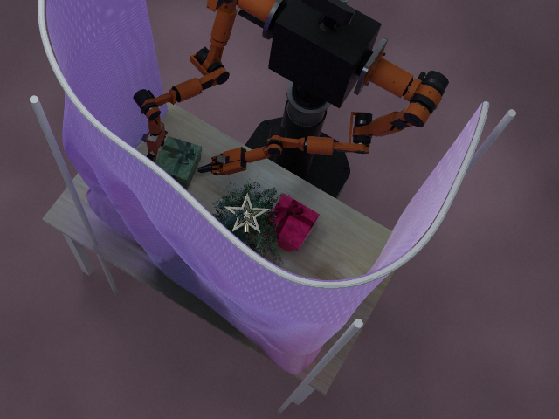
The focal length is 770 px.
- What's the as-the-crow-flies distance from the surface at (43, 120) to the star tree topper located at (257, 228) in metres? Tell me briefly.
- Straight line: 0.88 m.
- Depth reading at the star tree topper located at (257, 228) in metres? Tell me briefly.
- Approximately 2.55 m.
- What distance is the surface at (289, 44) from the camera at in metres? Tell me briefly.
- Roughly 2.37 m from the viewpoint.
- Need to know the nearer one: the surface at (43, 120) or the surface at (285, 55). Answer in a sentence.
- It's the surface at (43, 120).
